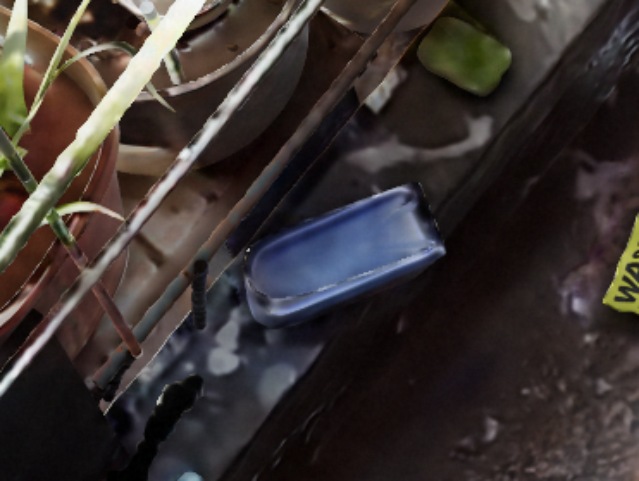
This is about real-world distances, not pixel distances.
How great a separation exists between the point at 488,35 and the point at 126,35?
0.301m

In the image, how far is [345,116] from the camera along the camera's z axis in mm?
2581

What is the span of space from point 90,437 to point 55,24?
0.835ft

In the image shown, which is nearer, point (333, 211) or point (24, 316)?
point (24, 316)

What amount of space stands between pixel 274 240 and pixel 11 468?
269 mm

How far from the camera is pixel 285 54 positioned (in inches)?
93.85

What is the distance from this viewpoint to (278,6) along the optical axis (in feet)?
7.742

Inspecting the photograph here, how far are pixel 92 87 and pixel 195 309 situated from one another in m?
0.251

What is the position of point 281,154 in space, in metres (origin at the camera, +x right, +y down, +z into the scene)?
(-0.024, -0.053, 2.422)

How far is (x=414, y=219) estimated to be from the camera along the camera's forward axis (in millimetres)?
2510

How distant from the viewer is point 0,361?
224.2 cm

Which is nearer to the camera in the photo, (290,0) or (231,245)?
(290,0)

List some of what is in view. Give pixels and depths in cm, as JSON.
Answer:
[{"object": "green sponge", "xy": [445, 54], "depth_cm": 255.9}, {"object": "blue rounded block", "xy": [295, 290], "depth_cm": 249.8}]

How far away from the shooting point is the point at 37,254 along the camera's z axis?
226.2cm

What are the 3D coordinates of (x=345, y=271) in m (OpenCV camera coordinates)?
(0.017, 0.020, 2.501)

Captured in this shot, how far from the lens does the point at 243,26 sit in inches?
92.81

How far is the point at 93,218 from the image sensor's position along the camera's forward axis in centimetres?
228.8

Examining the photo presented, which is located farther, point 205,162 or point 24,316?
point 205,162
